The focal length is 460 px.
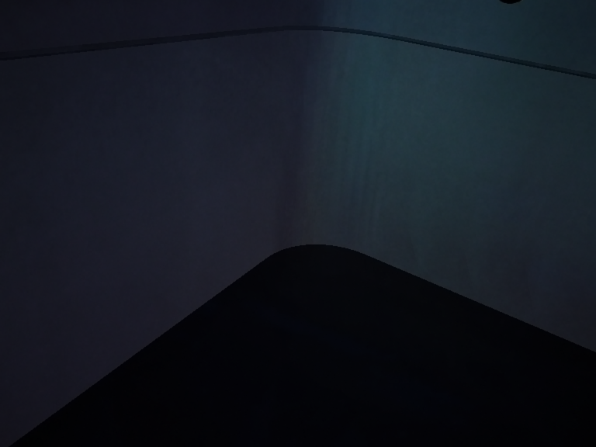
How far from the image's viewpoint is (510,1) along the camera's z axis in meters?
0.210
